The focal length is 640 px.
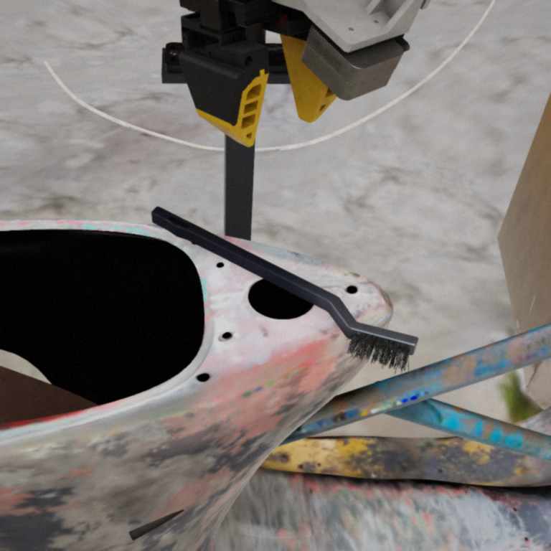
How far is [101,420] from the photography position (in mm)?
394

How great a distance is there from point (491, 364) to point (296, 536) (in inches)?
13.58

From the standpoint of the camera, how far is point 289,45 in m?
0.452

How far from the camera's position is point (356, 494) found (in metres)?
0.800

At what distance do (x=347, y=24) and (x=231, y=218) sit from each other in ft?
2.232

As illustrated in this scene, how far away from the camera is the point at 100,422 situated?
1.291 feet

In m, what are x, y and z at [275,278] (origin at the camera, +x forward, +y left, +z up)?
(0.482, 0.000, -0.002)

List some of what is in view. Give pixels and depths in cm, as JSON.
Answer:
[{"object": "black wire brush", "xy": [343, 316], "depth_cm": 44.8}, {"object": "cream hose", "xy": [431, 75], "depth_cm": 168.9}]

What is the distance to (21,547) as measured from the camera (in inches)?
17.47

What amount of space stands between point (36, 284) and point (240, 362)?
29.5cm

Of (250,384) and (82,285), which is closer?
(250,384)

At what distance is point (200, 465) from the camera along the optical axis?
443mm

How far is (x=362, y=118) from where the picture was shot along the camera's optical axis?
149.4 cm

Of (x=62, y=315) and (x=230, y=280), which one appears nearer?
(x=230, y=280)

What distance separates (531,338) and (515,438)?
0.489ft

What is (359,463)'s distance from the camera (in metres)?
0.923

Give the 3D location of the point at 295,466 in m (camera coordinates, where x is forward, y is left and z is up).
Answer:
(0.910, -0.028, -0.273)

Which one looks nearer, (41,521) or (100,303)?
(41,521)
